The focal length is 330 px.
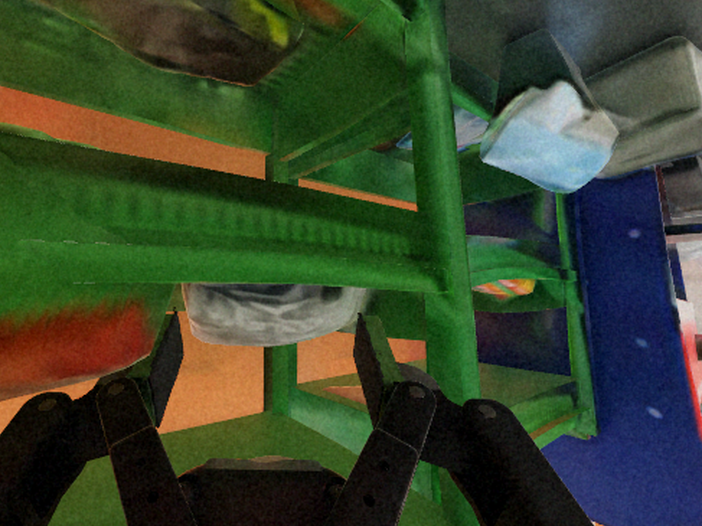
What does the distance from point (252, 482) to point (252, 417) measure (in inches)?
8.39

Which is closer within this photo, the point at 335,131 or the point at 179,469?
the point at 179,469

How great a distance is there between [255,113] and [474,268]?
0.231 metres

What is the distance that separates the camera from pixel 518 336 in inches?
19.95

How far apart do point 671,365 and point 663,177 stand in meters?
0.336

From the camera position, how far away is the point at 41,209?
68 millimetres

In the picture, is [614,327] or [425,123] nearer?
[425,123]

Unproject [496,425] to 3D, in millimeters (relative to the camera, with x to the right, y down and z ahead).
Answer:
(35, 44, 106)

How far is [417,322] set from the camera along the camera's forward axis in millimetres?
195

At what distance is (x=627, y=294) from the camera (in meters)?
0.446

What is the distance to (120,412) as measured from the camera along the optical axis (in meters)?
0.081

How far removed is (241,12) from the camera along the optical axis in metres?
0.179

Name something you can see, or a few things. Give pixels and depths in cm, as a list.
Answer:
- brown packet (215, 23): 18.3 cm
- grey container (678, 97): 32.6 cm

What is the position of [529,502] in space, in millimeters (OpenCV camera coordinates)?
(36, 53, 89)

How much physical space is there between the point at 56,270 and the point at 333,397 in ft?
0.896

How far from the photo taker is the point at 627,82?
351 mm

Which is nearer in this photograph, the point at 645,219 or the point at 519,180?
the point at 645,219

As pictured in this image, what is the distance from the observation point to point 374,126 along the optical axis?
0.927ft
